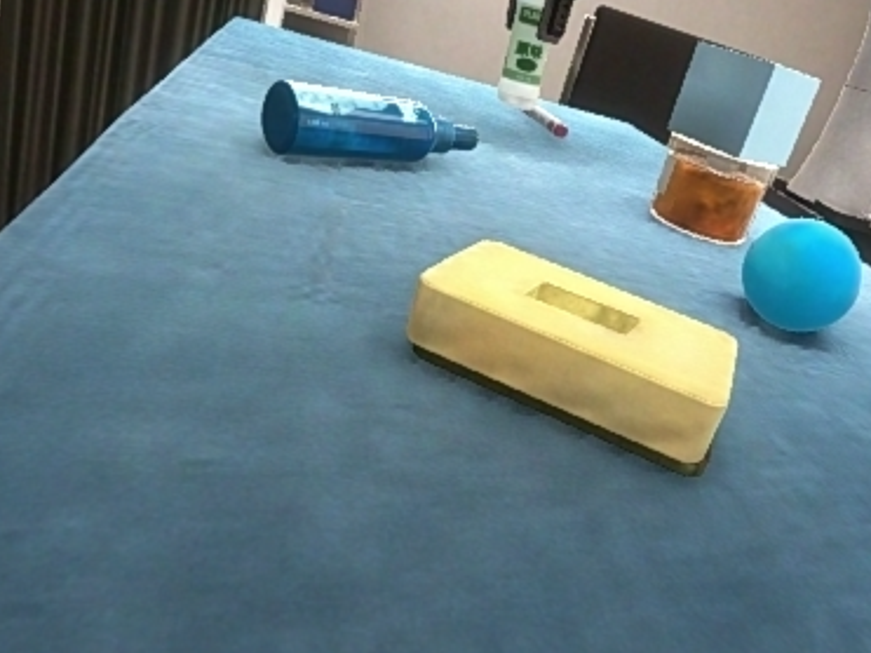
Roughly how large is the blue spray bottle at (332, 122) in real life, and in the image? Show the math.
Actual size ≈ 12.8 cm
Endpoints: (260, 115), (455, 134)
Apparent size = √((455 − 260)² + (134 − 115)²) = 196 px
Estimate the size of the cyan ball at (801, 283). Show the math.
Actual size ≈ 6.0 cm
Endpoints: (801, 218), (801, 330)
Apparent size = 330 − 218 = 112 px
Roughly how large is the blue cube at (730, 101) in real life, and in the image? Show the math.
Actual size ≈ 9.5 cm
Endpoints: (683, 84), (800, 127)
Apparent size = √((800 − 683)² + (127 − 84)²) = 125 px
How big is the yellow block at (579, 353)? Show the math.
Actual size ≈ 10.6 cm
Endpoints: (415, 288), (725, 412)
Apparent size = √((725 − 415)² + (412 − 288)²) = 334 px
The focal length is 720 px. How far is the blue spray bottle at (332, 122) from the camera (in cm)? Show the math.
Depth = focal length × actual size / apparent size = 720 × 12.8 / 196 = 47.0 cm
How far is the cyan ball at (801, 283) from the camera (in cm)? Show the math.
Depth = focal length × actual size / apparent size = 720 × 6.0 / 112 = 38.6 cm
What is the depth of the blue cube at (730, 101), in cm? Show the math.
Depth = focal length × actual size / apparent size = 720 × 9.5 / 125 = 54.7 cm
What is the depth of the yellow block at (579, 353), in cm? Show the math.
Depth = focal length × actual size / apparent size = 720 × 10.6 / 334 = 22.9 cm
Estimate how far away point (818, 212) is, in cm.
85.3
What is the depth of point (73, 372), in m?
0.19
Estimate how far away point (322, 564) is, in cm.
15.3
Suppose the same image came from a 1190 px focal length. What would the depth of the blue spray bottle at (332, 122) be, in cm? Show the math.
Depth = focal length × actual size / apparent size = 1190 × 12.8 / 196 = 77.7 cm
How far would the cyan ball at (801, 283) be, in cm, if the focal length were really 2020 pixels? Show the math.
Depth = focal length × actual size / apparent size = 2020 × 6.0 / 112 = 108.2 cm
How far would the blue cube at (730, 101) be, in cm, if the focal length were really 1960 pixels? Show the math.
Depth = focal length × actual size / apparent size = 1960 × 9.5 / 125 = 149.0 cm
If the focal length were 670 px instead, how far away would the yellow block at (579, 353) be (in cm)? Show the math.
Depth = focal length × actual size / apparent size = 670 × 10.6 / 334 = 21.3 cm
